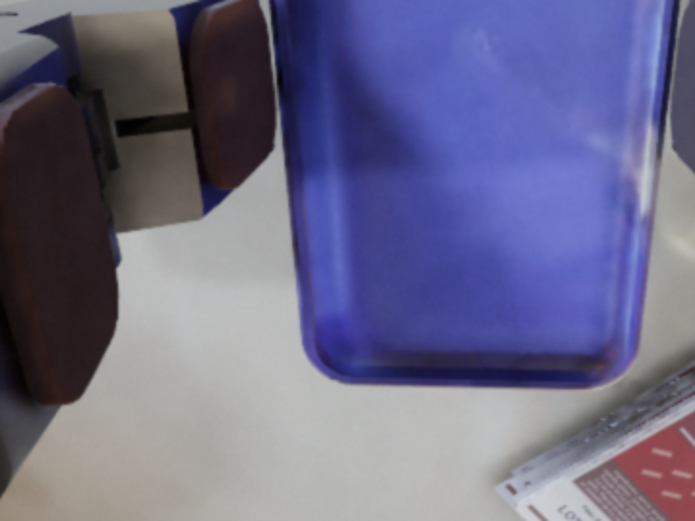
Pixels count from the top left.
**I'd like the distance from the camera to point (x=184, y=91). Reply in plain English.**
11.7cm, roughly.

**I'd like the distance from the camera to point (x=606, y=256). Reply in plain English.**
16.7cm, roughly.

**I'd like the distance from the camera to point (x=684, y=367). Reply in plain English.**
24.2cm, roughly.

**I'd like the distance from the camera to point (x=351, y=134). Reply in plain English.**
16.4cm, roughly.

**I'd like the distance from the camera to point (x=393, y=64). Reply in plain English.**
15.6cm, roughly.

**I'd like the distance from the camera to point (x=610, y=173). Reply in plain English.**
15.8cm, roughly.

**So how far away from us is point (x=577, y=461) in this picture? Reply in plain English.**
Close to 25.0cm.

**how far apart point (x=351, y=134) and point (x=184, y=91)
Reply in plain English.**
Roughly 5.4cm.

